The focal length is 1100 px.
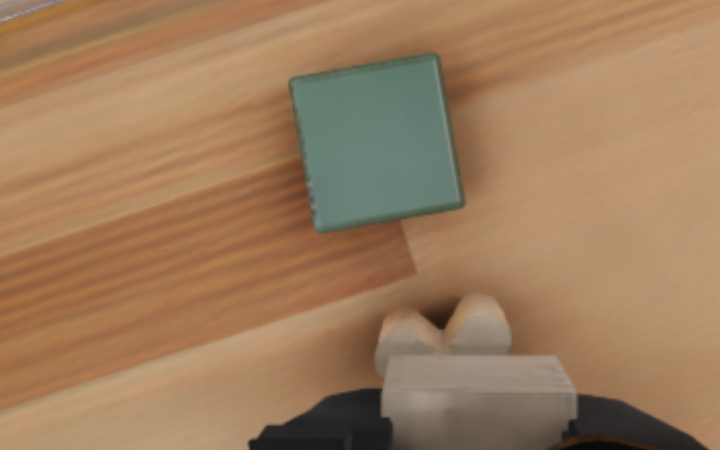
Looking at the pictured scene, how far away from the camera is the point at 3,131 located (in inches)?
9.37

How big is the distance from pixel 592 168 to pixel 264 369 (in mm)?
81

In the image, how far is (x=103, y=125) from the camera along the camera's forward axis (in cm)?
23.6

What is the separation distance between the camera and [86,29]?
23.5 cm

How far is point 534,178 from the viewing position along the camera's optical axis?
231 mm

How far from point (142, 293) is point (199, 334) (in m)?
0.015

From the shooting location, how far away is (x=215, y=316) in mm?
238

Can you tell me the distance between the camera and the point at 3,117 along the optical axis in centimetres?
23.8

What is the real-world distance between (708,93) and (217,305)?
0.113m

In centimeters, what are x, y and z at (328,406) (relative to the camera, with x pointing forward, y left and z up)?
(17.5, 0.5, -2.8)

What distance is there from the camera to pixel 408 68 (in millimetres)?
202

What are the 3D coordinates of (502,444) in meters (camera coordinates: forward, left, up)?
(0.164, -0.021, -0.032)

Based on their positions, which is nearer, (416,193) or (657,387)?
(416,193)

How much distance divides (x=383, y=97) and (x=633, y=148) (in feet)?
0.197

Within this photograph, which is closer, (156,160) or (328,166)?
(328,166)

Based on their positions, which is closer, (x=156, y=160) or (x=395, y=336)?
(x=395, y=336)

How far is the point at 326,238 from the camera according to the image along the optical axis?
0.235m
